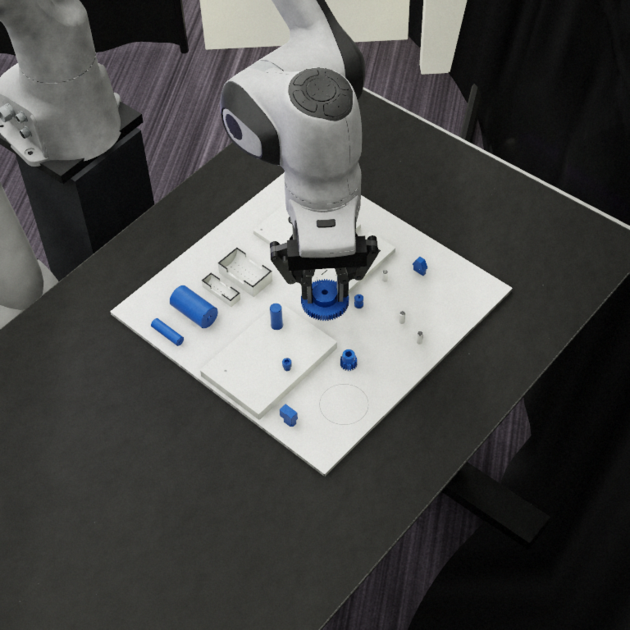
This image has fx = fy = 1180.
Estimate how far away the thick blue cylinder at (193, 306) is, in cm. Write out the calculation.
Actual size ≈ 6.7 cm
Edge pixels: (173, 291), (213, 321)
Size in pixels = √((213 - 173)² + (321 - 291)²) = 50 px
Distance from the camera = focal length × actual size / size in pixels = 1180 × 6.7 / 50 = 158.1 cm
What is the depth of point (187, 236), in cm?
168.0
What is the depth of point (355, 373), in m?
1.518
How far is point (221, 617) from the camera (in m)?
1.323
